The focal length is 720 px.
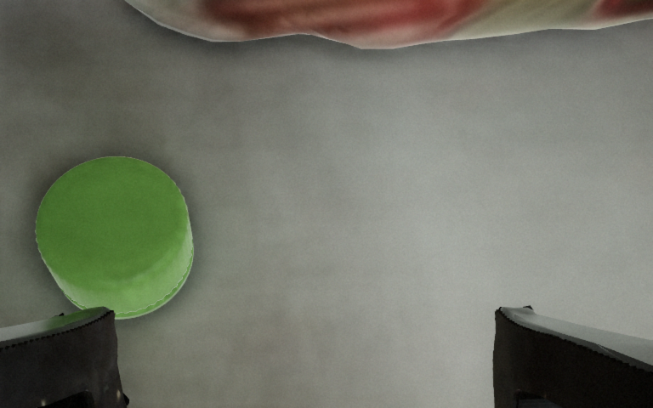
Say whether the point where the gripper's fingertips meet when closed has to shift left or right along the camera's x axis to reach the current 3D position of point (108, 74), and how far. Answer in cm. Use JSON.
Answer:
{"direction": "left", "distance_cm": 5.0}

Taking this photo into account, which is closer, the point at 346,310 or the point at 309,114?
the point at 346,310

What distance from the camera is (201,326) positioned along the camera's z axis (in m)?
0.151

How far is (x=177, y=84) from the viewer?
17.6 centimetres

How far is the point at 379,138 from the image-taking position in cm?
17.6

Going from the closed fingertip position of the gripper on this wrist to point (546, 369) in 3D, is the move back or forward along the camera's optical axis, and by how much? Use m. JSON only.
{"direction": "back", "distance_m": 0.024}

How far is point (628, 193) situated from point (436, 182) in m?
0.049

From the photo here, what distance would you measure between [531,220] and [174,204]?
8.5 cm

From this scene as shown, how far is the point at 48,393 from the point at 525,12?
0.129 m

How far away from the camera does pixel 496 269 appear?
0.541 ft

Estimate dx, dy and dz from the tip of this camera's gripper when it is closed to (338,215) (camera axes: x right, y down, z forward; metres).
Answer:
(0.006, -0.019, 0.061)

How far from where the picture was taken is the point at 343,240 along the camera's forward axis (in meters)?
0.164

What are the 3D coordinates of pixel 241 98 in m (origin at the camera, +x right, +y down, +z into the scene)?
(-0.021, -0.026, 0.177)

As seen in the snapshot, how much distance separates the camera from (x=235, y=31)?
0.570 feet

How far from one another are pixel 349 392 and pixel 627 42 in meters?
0.126

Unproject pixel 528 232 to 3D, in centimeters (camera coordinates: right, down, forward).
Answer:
(4.8, 0.7, 17.0)

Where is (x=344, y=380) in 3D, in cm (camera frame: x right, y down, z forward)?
(0.4, 3.7, 15.0)

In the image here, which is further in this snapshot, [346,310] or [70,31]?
[70,31]

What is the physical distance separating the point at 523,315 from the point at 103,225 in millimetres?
82

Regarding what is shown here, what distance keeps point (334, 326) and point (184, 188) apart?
47 millimetres

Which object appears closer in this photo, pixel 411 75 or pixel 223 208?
pixel 223 208

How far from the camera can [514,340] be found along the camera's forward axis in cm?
9.1

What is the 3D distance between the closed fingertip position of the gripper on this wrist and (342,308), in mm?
52

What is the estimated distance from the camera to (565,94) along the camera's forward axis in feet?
0.620

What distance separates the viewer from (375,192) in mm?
170
